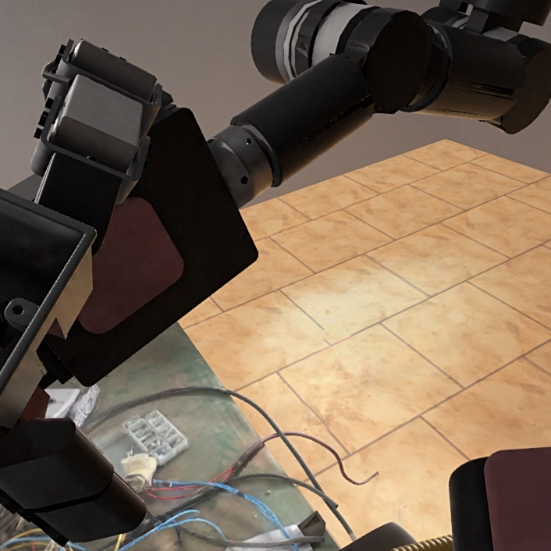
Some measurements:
Can you tell how far the spot at pixel (20,183) is from the camera? I need it in inches. No need to be exact. Answer in JSON.
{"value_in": 12}

Can you tell how far the black outlet box seen at (30,233) is from the camera? I need it in inches. No need to be exact. Answer in JSON.
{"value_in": 7}

Can you tell how far the dark grey cable seen at (196,499) is from the camera? I need it in inches. No need to be exact. Answer in JSON.
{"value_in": 33}

Can you tell how far the spot at pixel (74,446) is from the camera? I need it in inches. No need to be exact. Answer in JSON.
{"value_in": 8}

Can you tell how far the spot at pixel (27,364) is from the camera? I need it in inches. No need to be exact. Answer in JSON.
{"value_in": 7}

Can you tell how far the spot at pixel (322,67) is from the camera? I need it in inches. No need to be exact. Answer in JSON.
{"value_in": 14}

Can you tell me whether the spot at pixel (99,101) or the spot at pixel (330,24) is closer to the camera? Answer in JSON.
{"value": "spot at pixel (99,101)"}

